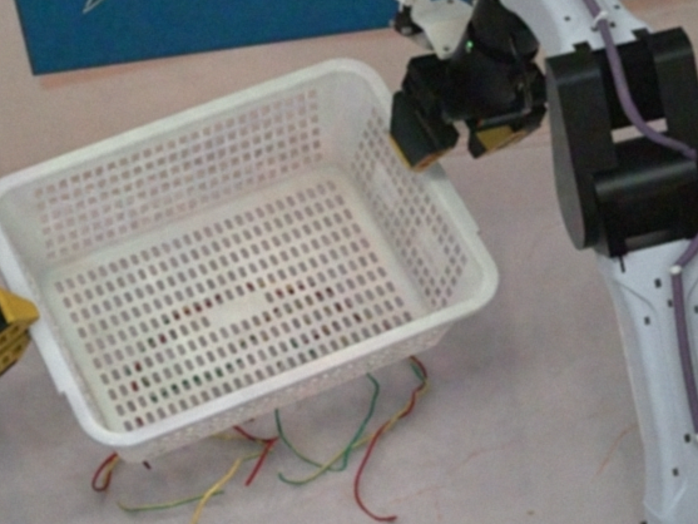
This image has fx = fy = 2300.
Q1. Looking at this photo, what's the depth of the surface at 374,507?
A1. 1.80 m.

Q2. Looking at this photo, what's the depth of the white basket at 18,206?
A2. 1.83 m.

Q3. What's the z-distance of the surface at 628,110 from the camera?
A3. 1.42 m.

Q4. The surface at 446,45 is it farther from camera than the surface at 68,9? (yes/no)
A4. No.

